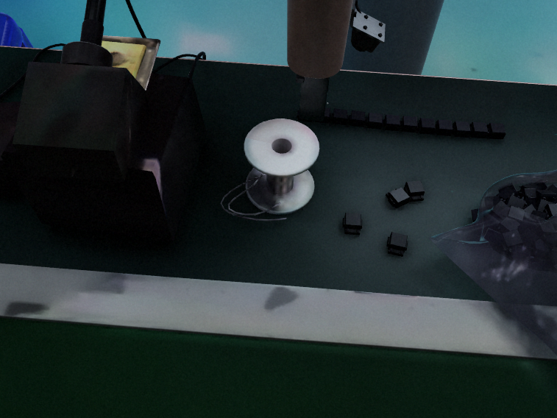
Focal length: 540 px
**Question:** The white strip at (379,315) — depth? No need to be exact.
**Answer:** 46 centimetres.

**Question:** What's the camera's distance to the black connector at (396,243)? No need to be exact.
**Answer:** 50 centimetres.

**Question:** What depth would a depth sensor at the camera report for the soldering iron stand at (60,136)? No need to be exact.
**Answer:** 38 centimetres.

**Question:** What's the depth to the white solder spool at (272,171)? No need to be exact.
**Answer:** 48 centimetres.

